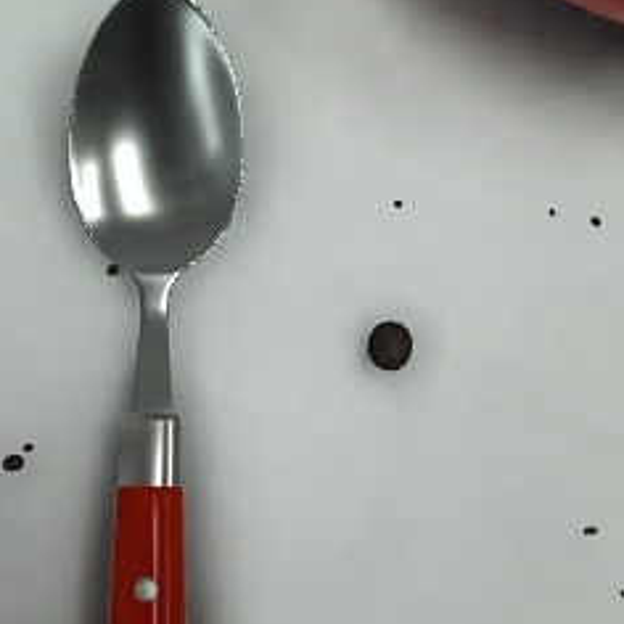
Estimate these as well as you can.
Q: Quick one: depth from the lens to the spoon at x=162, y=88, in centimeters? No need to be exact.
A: 22 centimeters
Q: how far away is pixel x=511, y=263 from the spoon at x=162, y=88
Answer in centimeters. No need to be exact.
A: 9 centimeters
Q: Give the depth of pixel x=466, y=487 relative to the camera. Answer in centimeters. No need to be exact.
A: 22 centimeters
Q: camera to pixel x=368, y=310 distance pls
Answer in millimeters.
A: 225 millimeters
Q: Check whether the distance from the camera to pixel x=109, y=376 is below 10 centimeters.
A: no
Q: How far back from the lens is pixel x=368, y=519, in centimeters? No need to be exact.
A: 21 centimeters
